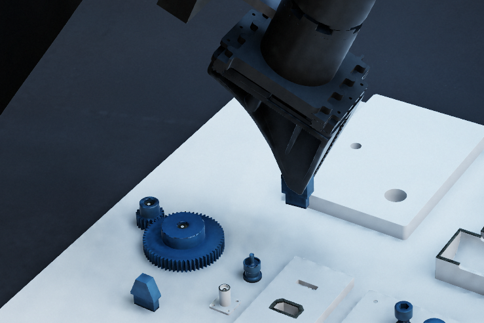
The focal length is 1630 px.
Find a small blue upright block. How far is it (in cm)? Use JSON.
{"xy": [148, 291], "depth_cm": 116.5}
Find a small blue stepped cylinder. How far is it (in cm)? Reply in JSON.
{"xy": [249, 268], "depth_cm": 118.7}
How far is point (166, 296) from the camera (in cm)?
118.9
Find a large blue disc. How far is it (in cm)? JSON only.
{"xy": [159, 243], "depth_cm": 122.4}
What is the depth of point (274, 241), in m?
1.233
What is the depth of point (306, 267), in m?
1.192
